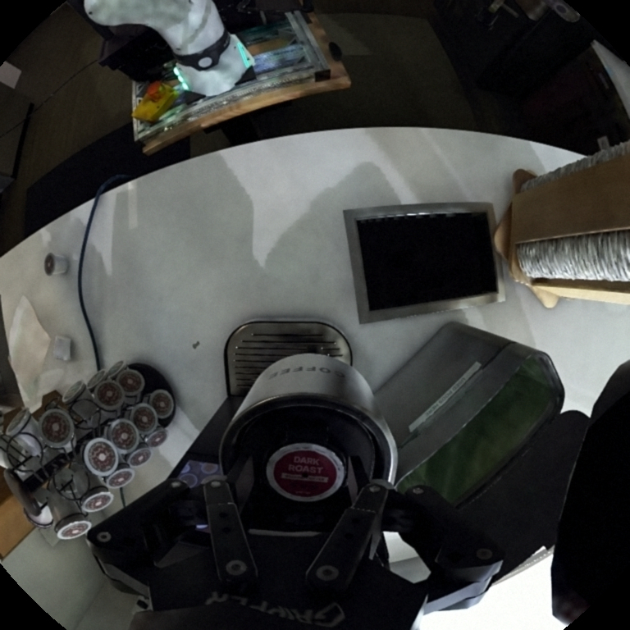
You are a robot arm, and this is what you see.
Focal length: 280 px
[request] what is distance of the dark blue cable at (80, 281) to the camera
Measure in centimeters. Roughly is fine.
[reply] Approximately 41 centimeters
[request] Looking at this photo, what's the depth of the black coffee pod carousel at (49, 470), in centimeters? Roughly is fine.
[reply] Approximately 19 centimeters
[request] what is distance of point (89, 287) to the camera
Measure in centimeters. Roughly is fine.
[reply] Approximately 44 centimeters
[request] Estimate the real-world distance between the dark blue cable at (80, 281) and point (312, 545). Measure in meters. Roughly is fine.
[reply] Approximately 0.59 meters
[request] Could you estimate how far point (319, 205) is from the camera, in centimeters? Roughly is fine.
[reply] Approximately 42 centimeters
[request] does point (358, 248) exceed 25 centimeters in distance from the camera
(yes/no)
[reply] Yes
